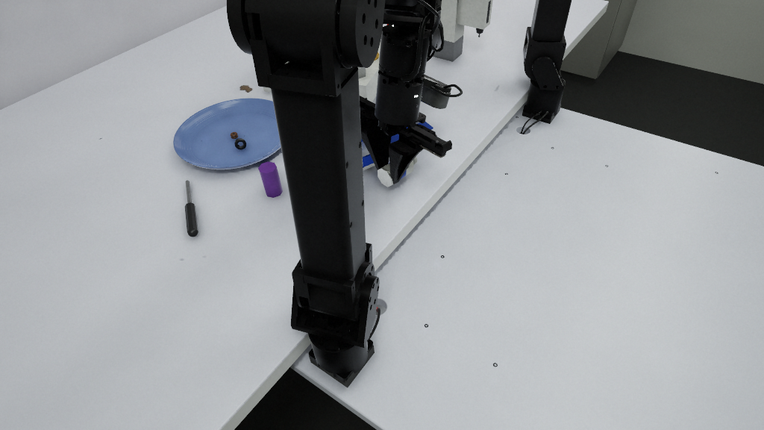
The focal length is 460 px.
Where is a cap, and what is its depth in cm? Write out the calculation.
Pixel: (267, 172)
Edge pixels: (265, 162), (276, 197)
Apparent size = sqrt((276 - 265)^2 + (197 - 162)^2) = 37 px
True size ≈ 5.3 cm
Depth = focal length * true size / apparent size = 460 * 5.3 / 37 = 65.9 cm
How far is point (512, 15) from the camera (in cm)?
107.5
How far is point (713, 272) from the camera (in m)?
0.605
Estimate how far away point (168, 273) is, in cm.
57.7
